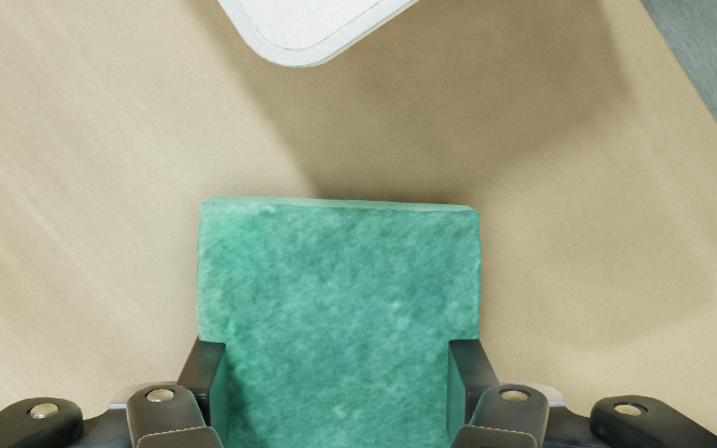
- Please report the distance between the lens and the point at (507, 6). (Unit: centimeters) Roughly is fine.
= 19
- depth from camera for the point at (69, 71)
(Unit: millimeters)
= 189
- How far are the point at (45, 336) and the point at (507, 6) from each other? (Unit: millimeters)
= 136
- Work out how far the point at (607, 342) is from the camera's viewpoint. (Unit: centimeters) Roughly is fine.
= 20
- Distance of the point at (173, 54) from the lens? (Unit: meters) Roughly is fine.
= 0.19
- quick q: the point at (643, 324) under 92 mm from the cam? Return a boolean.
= false
